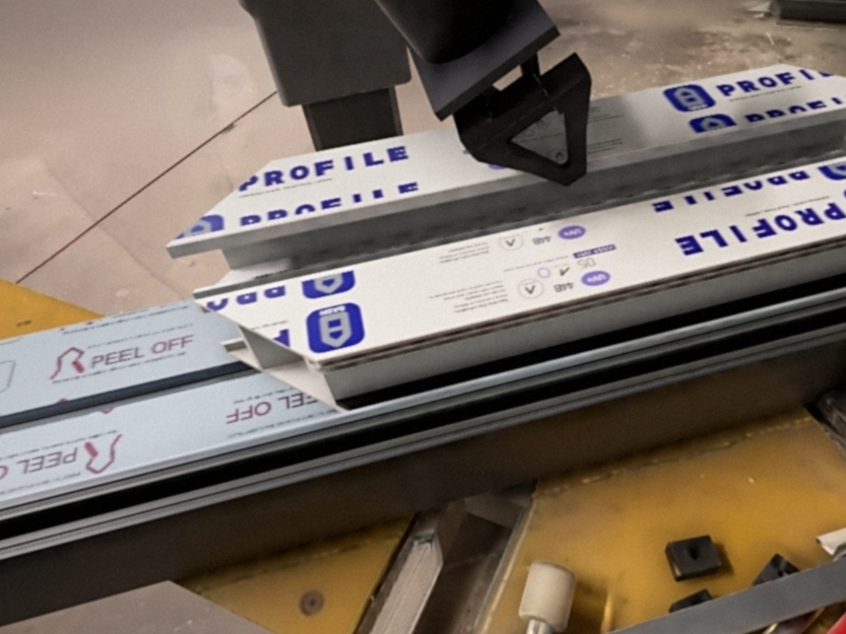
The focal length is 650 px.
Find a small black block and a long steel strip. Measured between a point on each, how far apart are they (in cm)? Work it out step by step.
Small black block: pixel (684, 567), depth ≈ 29.3 cm
Long steel strip: pixel (793, 601), depth ≈ 27.0 cm
Difference in the image plane ≈ 3.9 cm
Depth difference = 29.3 − 27.0 = 2.3 cm
Distance = √(difference in the image plane² + depth difference²) = √(3.9² + 2.3²) = 4.5 cm
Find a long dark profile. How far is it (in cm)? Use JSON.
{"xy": [309, 464], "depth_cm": 27.8}
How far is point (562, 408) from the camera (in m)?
0.291
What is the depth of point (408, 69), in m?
0.812
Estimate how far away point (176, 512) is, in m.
0.265
